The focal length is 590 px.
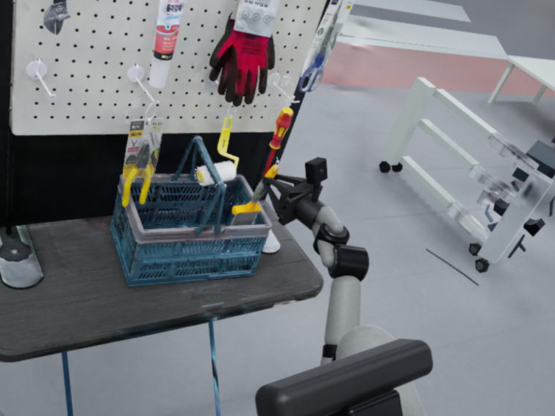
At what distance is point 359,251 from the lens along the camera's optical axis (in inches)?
41.38

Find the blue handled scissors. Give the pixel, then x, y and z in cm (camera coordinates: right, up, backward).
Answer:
(327,41), at (10.0, 33.4, -118.9)

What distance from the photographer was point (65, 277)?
120.4 centimetres

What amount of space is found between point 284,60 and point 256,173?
0.357 m

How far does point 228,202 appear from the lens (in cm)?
145.7

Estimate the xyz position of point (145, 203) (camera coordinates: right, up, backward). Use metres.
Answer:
(-0.303, 0.009, -1.355)

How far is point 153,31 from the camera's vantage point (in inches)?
42.85

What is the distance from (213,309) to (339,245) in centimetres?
35.5

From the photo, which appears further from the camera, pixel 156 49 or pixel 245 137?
pixel 245 137

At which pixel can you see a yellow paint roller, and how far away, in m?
(227, 170), 1.259 m

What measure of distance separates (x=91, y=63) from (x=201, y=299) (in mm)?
529

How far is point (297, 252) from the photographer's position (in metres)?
1.499

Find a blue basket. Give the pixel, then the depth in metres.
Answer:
(168, 239), 1.195 metres

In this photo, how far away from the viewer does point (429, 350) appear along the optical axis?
54.0 cm

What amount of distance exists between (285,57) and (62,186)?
21.81 inches

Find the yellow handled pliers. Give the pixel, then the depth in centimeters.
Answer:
[141, 134], 112.0 centimeters

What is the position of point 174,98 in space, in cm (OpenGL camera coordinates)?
(-21.0, 22.3, -120.5)

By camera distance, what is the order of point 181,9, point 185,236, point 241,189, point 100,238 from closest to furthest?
point 181,9, point 185,236, point 100,238, point 241,189

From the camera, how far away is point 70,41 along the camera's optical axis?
1.025 meters

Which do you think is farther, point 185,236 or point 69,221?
point 69,221

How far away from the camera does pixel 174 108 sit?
1.221 metres
